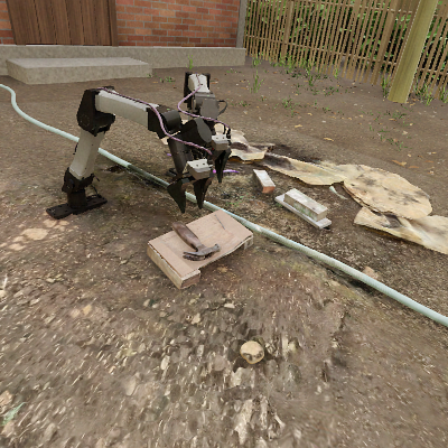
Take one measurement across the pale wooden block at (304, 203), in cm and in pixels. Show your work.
True size ≈ 20.1 cm
Edge pixels: (285, 192), (325, 217)
Apparent size = √((325 - 285)² + (217 - 192)²) = 47 px
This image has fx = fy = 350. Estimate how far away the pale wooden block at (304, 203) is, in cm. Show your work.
Depth = focal length × true size / apparent size = 350 × 20.1 / 47 = 149.7 cm
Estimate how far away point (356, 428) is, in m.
0.721
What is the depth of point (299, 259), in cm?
114.3
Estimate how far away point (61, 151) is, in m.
1.666
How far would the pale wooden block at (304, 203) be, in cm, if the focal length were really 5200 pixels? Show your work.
Depth = focal length × true size / apparent size = 5200 × 20.1 / 47 = 2223.8 cm
